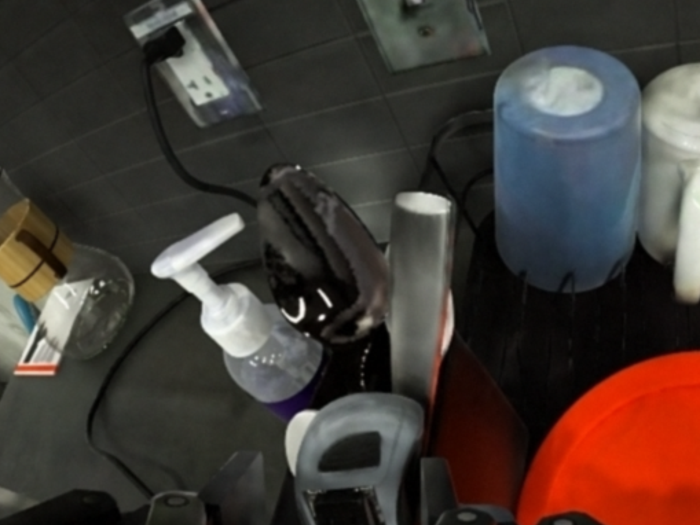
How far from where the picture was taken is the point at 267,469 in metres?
0.370

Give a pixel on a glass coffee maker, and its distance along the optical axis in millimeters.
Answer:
(28, 260), 467 millimeters

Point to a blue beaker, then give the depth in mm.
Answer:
(582, 129), 204 mm

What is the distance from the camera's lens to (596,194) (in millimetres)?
227

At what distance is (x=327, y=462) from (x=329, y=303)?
0.087 m

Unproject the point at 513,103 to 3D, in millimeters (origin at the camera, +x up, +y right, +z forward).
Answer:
(72, 73, 224)

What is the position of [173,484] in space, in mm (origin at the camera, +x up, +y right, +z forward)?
(-181, -147, 396)

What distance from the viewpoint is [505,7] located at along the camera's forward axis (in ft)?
0.885

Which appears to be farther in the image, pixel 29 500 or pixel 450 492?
pixel 29 500

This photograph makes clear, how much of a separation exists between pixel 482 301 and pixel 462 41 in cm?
16.6

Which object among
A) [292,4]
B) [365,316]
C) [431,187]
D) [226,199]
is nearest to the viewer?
[365,316]

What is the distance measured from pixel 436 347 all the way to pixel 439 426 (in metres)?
0.035

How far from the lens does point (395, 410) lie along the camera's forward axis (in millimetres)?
137

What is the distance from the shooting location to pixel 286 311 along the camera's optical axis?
224 mm

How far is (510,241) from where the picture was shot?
0.945ft

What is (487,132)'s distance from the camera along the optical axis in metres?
0.346

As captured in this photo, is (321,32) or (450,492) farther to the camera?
(321,32)

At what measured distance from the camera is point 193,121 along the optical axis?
15.42 inches

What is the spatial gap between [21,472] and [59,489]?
0.088 metres
